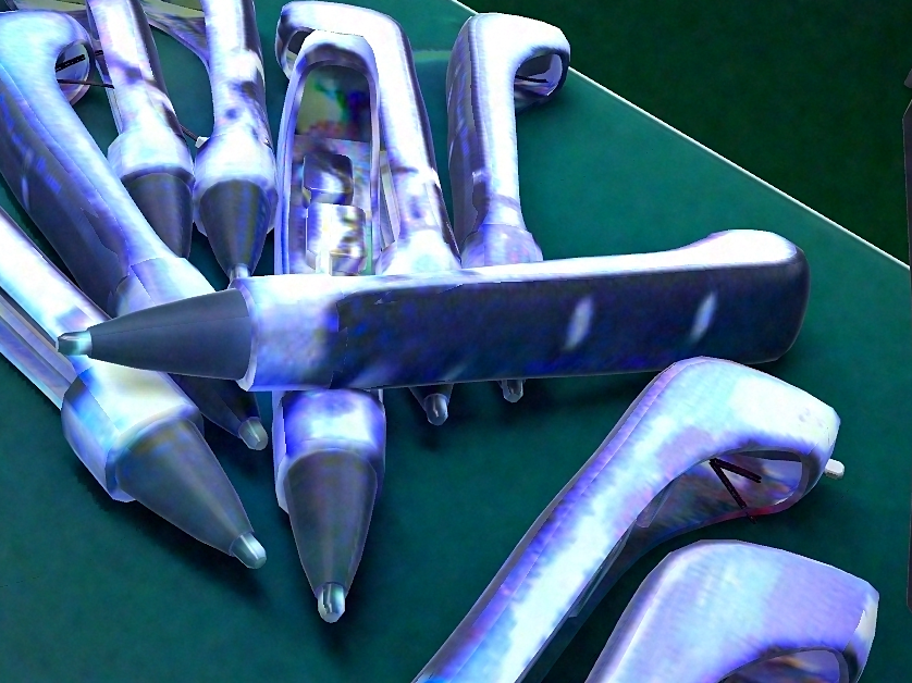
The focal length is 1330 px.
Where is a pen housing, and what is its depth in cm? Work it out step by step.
Pixel: (576, 302)
Opposite edges: (430, 271), (438, 383)
Span in the image = √((438 - 430)² + (383 - 271)²) = 112 px
True span ≈ 2.3 cm
Depth = focal length × true span / span in the image = 1330 × 2.3 / 112 = 27.3 cm
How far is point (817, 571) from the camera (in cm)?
22.9
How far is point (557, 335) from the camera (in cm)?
27.9
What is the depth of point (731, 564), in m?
0.226
